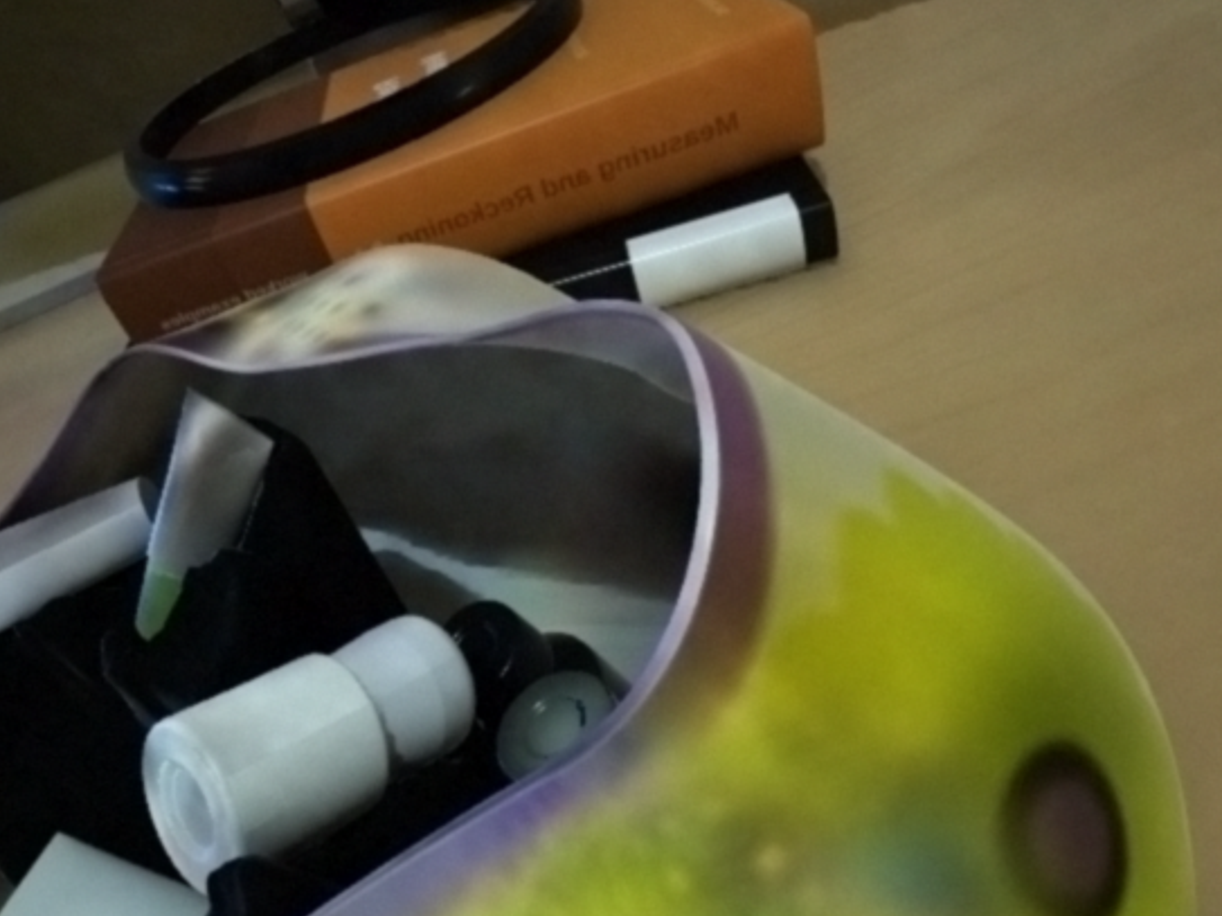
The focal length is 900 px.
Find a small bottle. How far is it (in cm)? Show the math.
Location: (284, 743)
Edges: (153, 823), (472, 679)
Span in pixels = √((472 - 153)² + (823 - 679)²) = 350 px
Real span ≈ 4.3 cm
Distance from the camera = focal length · real span / span in pixels = 900 · 4.3 / 350 = 11.1 cm
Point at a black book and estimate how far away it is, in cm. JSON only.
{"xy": [739, 244], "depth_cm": 28.5}
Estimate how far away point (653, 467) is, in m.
0.182
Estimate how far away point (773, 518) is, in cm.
6.3
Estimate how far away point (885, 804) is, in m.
0.067
